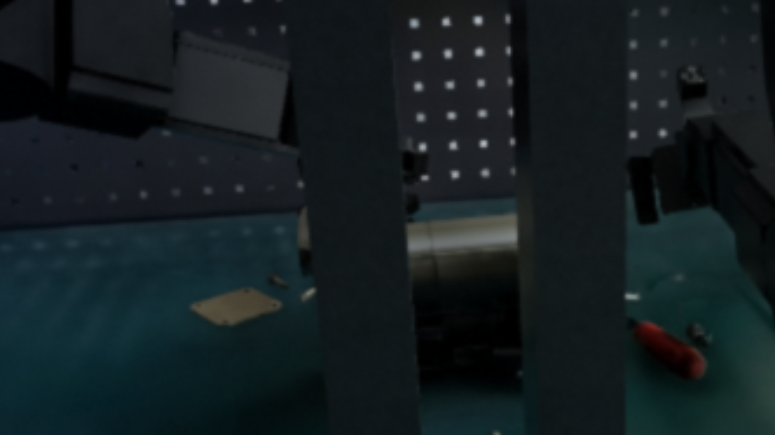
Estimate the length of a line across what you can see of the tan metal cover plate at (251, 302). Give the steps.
Real span ≈ 7.1 cm
Opposite edges: (201, 317), (269, 297)
Span in pixels = √((269 - 201)² + (317 - 297)²) = 71 px
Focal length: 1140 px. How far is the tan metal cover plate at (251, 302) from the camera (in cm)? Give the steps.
Depth = focal length · real span / span in pixels = 1140 · 7.1 / 71 = 114.0 cm
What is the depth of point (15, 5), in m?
0.787
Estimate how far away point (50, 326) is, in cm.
109.1
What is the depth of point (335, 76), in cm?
44.9
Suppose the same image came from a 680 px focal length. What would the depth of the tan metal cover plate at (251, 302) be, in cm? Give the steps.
Depth = focal length · real span / span in pixels = 680 · 7.1 / 71 = 68.0 cm
